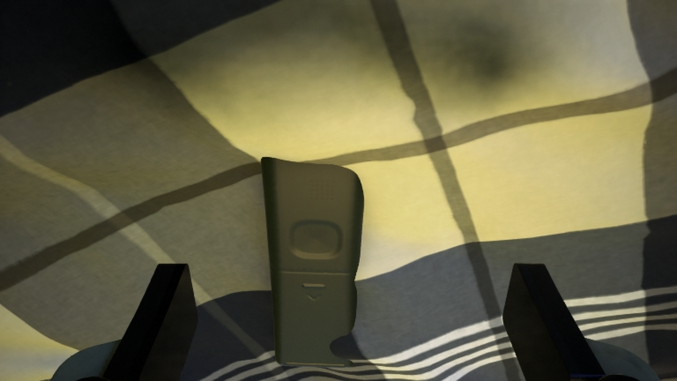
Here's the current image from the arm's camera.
From the spot at pixel (432, 354) to the remote at pixel (326, 303) it is 2.9 in.
The straight-line distance between the spot at pixel (204, 322) and the spot at pixel (673, 23) is 10.5 in.
Relative to the camera, the spot at pixel (462, 177) sits at a depth of 8.5 in.
The distance of the spot at pixel (58, 343) from the spot at pixel (462, 177) is about 9.2 in.
The camera's distance to the remote at pixel (326, 303) comes out to 10.5 in.
The actual distance between the spot at pixel (435, 53) and the spot at pixel (515, 64) is close to 1.1 in.
Seen from the camera, the spot at pixel (432, 354) lies at a depth of 11.4 in.
